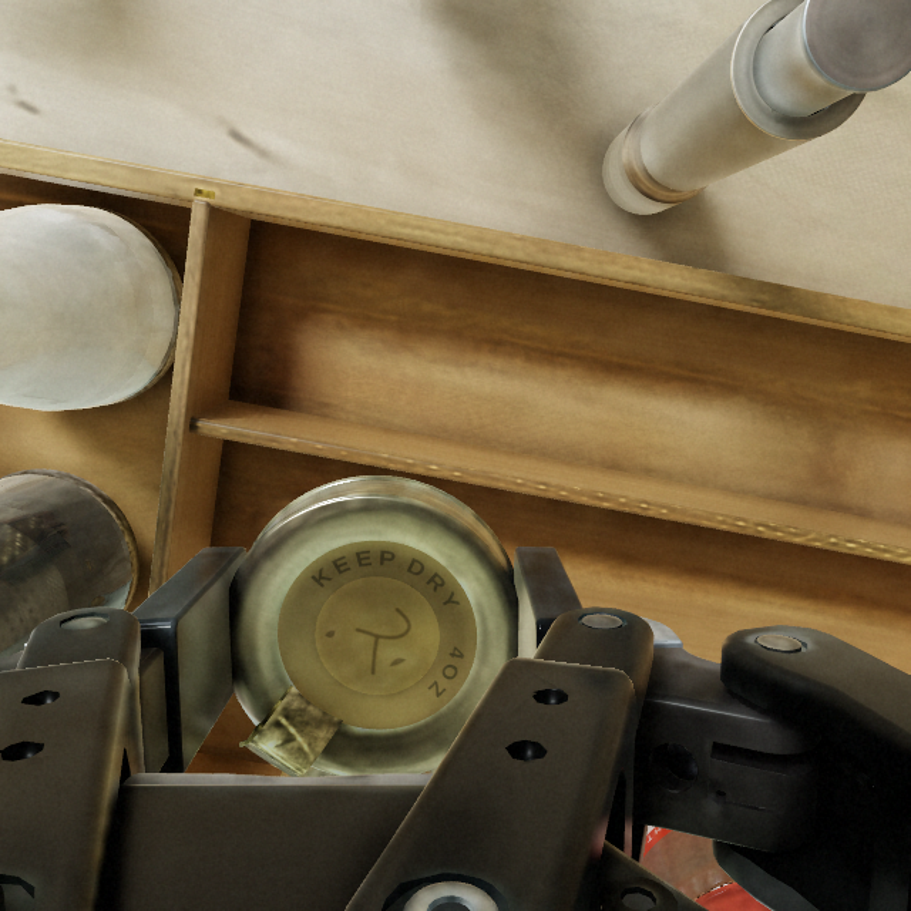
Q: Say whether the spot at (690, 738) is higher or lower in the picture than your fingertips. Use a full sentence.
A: The spot at (690, 738) is lower in the picture.
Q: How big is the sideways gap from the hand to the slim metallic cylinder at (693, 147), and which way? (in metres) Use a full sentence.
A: The TCP must translate sideways to align with the slim metallic cylinder at (693, 147), by 0.064 m right.
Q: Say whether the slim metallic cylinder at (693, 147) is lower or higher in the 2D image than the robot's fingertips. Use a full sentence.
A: The slim metallic cylinder at (693, 147) is higher in the 2D image.
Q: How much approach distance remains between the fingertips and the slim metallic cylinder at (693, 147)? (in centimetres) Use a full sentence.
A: The forward offset of the slim metallic cylinder at (693, 147) from the gripper's fingertips along the approach axis is 4.7 cm.
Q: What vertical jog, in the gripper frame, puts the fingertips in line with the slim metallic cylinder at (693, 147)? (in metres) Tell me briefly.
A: You'd move 0.084 m up.
